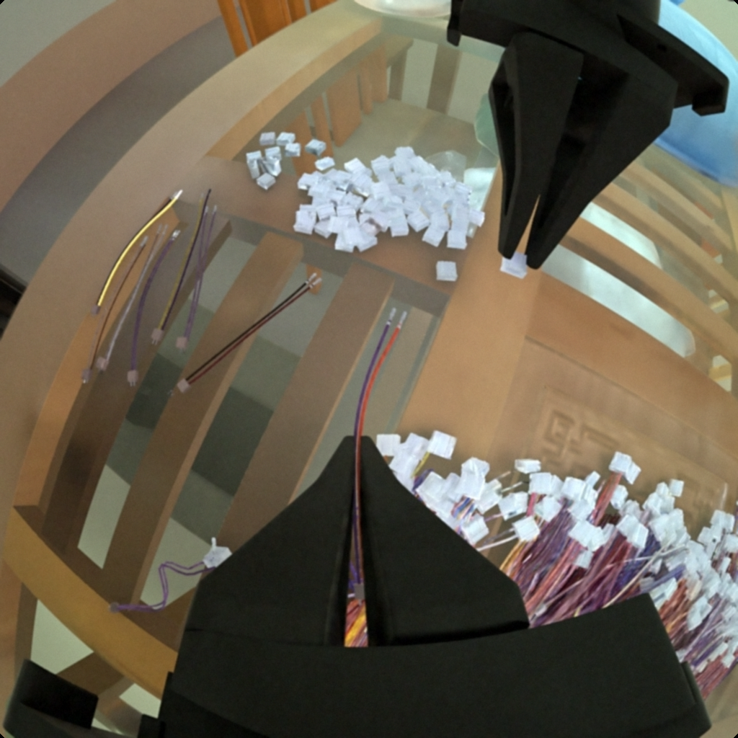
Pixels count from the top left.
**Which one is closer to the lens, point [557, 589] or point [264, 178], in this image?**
point [557, 589]

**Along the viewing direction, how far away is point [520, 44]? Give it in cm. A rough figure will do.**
6 cm

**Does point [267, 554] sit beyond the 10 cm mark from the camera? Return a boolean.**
false

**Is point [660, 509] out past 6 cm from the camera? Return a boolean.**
true

